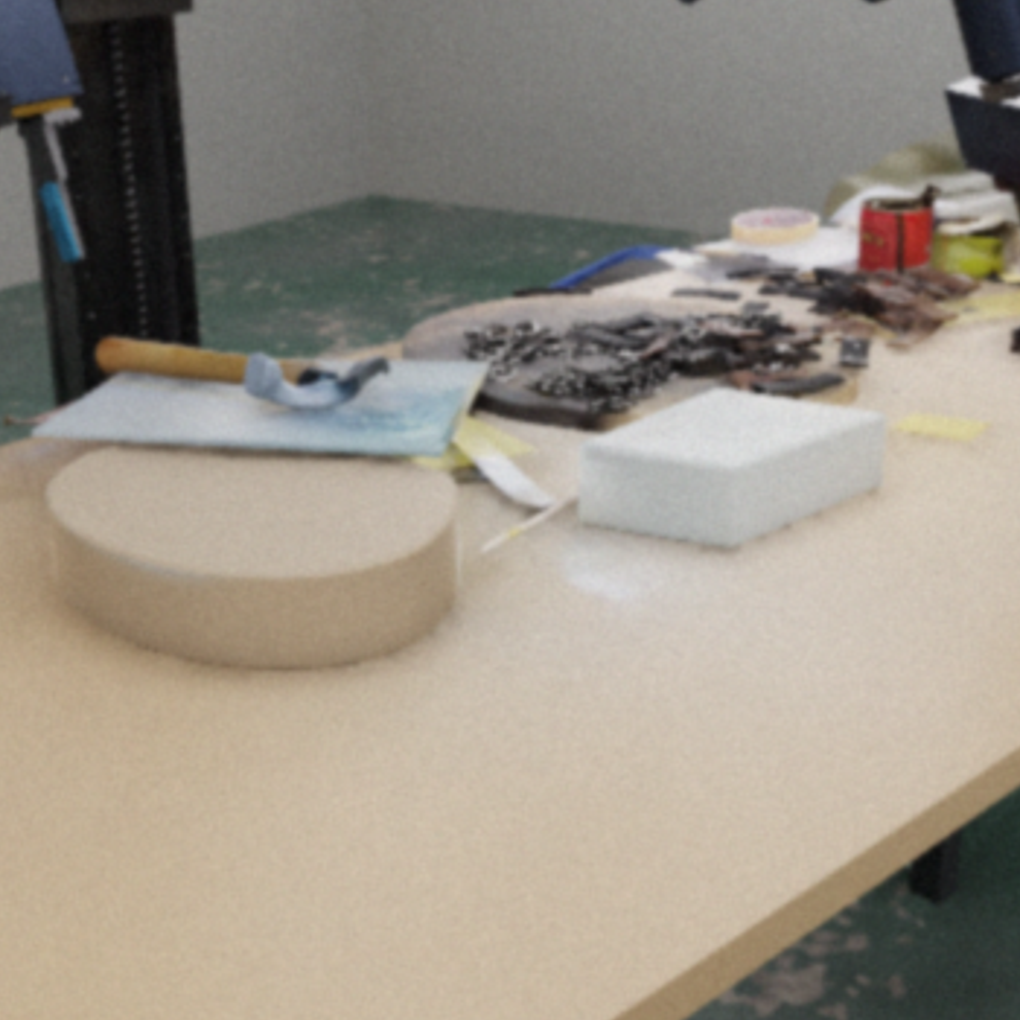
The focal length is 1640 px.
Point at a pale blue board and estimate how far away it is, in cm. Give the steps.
Location: (400, 400)
Edges: (64, 409), (469, 409)
Size in the image = 469 - 64 = 405 px
Actual size ≈ 25.3 cm
Depth = focal length × actual size / size in the image = 1640 × 25.3 / 405 = 102.4 cm
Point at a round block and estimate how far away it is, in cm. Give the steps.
Location: (234, 526)
Edges: (52, 548), (460, 568)
Size in the image = √((460 - 52)² + (568 - 548)²) = 408 px
Actual size ≈ 21.1 cm
Depth = focal length × actual size / size in the image = 1640 × 21.1 / 408 = 84.8 cm
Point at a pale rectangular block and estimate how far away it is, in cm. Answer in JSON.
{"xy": [715, 476], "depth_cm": 89.5}
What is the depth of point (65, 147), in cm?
156.8
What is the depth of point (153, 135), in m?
1.663
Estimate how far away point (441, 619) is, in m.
0.828
